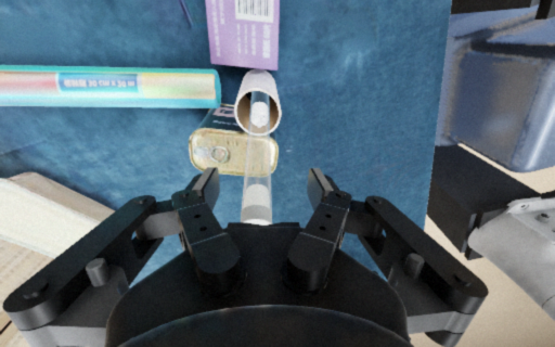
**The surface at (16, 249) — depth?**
about 24.6 inches

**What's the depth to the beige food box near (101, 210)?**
about 14.4 inches

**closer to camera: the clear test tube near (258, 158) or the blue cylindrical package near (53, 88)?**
the clear test tube

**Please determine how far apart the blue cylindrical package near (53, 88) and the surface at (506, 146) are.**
about 26.0 inches

